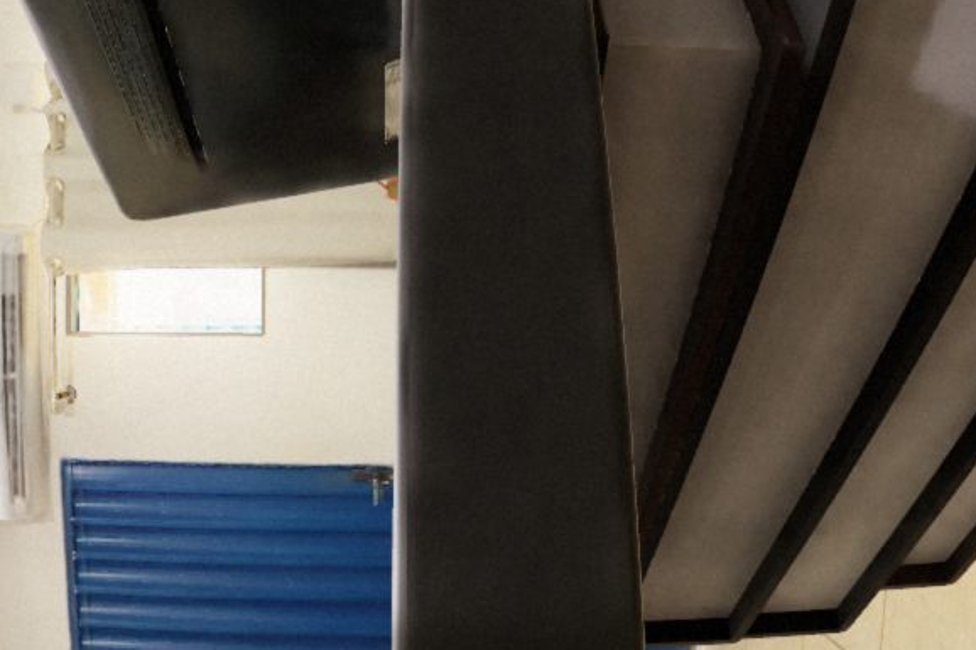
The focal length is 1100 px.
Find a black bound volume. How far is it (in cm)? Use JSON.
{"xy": [473, 520], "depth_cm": 9.0}
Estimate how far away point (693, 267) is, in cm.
16.7
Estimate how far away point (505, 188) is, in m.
0.104
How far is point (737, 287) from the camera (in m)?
0.160
